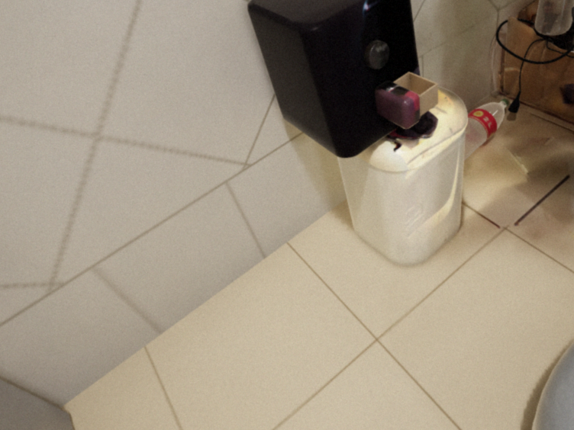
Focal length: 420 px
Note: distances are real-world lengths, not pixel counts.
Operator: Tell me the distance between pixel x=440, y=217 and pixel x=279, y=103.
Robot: ~48.8 centimeters
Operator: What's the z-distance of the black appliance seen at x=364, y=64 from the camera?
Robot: Its depth is about 72.3 centimeters.
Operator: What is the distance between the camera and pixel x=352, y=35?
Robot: Roughly 68.1 centimeters from the viewpoint.
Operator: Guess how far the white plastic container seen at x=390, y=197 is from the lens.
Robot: Somewhere near 93.2 centimeters.
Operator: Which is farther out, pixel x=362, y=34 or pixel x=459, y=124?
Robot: It's pixel x=459, y=124.
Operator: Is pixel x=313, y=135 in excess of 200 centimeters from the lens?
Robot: no
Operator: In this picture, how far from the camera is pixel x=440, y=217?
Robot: It's about 103.4 centimeters away.
